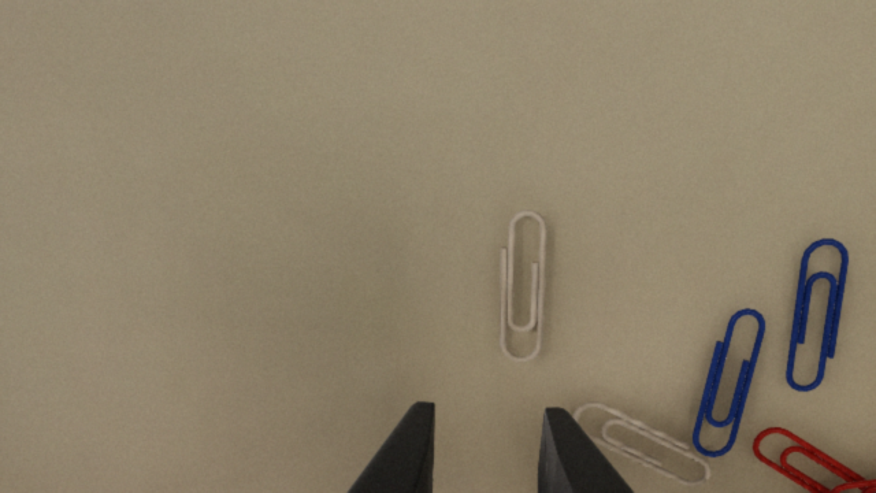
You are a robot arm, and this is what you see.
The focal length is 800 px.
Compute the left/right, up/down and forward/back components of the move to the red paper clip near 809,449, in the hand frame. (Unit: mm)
57 mm to the right / 16 mm down / 17 mm forward.
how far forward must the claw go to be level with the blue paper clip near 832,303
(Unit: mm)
23 mm.
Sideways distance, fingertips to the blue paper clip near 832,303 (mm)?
56 mm to the right.
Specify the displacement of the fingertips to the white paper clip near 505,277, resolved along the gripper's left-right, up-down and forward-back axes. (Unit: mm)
3 mm to the right / 13 mm up / 24 mm forward.
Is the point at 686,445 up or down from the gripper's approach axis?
Down.
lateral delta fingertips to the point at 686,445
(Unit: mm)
36 mm to the right.
